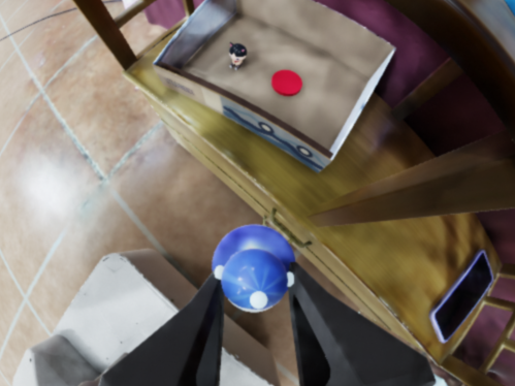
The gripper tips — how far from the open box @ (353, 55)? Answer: Roughly 37.3 cm.
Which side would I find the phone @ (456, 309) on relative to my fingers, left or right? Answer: Right.
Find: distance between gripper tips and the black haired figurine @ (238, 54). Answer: Roughly 31.5 cm.
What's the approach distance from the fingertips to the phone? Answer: Roughly 9.2 cm.
